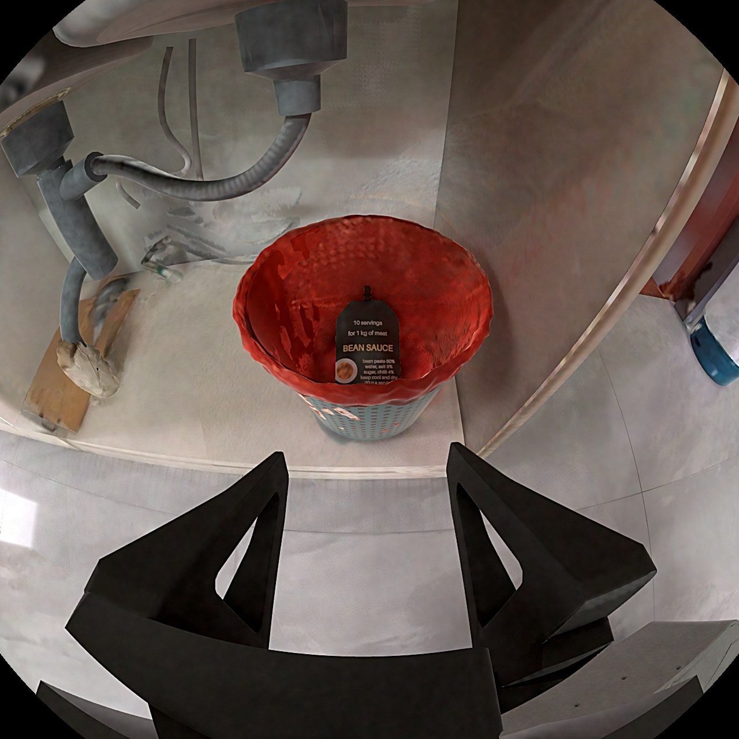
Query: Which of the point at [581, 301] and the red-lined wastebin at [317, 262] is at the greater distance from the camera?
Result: I think the red-lined wastebin at [317, 262].
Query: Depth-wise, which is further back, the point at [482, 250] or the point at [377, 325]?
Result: I'd go with the point at [377, 325].
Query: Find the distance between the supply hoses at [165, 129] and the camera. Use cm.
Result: Its depth is about 34 cm.
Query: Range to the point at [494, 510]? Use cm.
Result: 7 cm from the camera.
